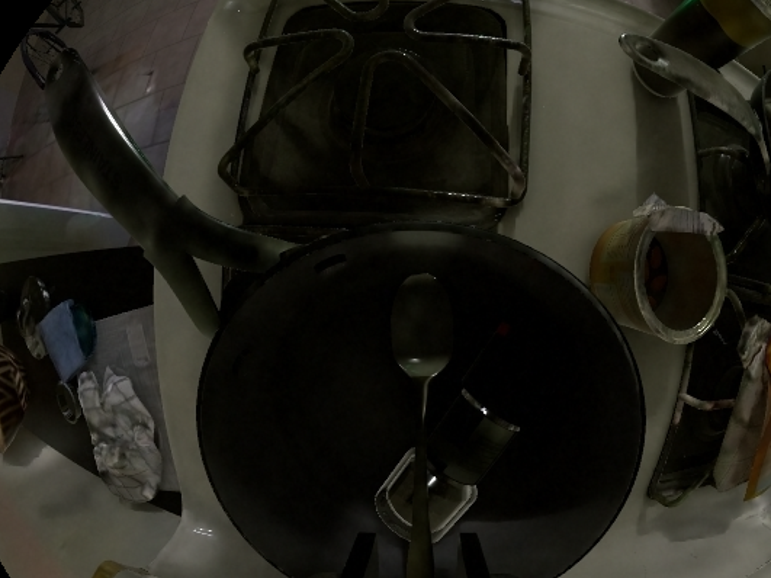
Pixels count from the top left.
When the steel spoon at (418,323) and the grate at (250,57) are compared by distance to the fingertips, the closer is the steel spoon.
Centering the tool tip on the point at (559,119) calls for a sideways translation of 10.7 cm to the right.
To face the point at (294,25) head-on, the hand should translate 11.5 cm to the left and 36.6 cm up.
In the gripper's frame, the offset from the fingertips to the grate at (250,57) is 12.8 cm to the left, 29.6 cm up and 3.7 cm forward.
